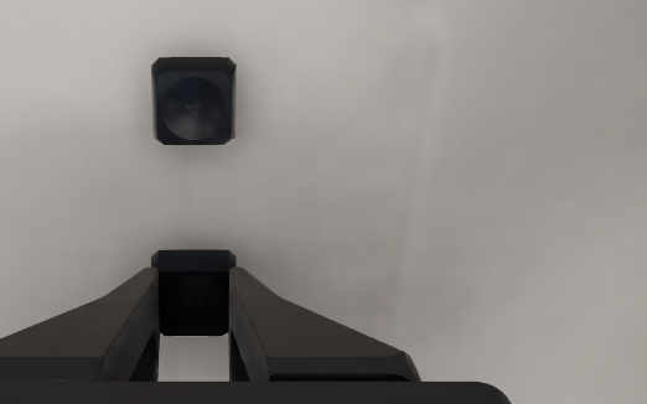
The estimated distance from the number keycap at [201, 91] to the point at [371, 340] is eight centimetres.
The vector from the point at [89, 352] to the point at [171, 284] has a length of seven centimetres.
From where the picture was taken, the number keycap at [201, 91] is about nineteen centimetres away.
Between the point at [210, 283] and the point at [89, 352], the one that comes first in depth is the point at [89, 352].
